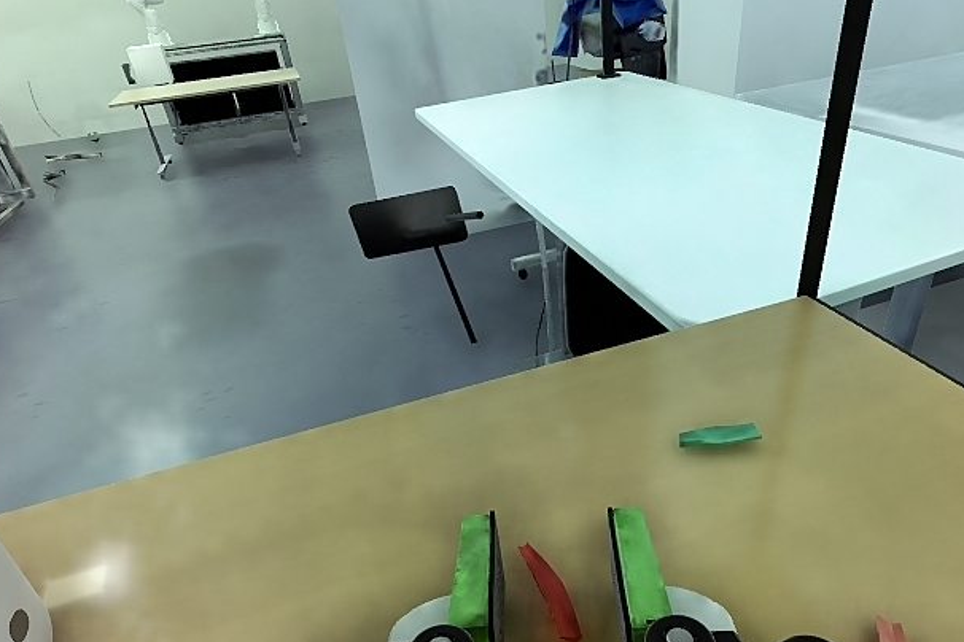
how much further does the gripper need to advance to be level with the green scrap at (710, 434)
Looking down the gripper's axis, the fingertips are behind the green scrap at (710, 434) by 49 millimeters.
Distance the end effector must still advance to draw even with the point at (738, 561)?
Measured along the approach axis, the fingertips are short of the point at (738, 561) by 5 millimeters.
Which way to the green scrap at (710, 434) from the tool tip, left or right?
Relative to the gripper, the green scrap at (710, 434) is on the right.
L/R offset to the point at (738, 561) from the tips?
Taken left-right from the claw, the point at (738, 561) is located 48 millimeters right.
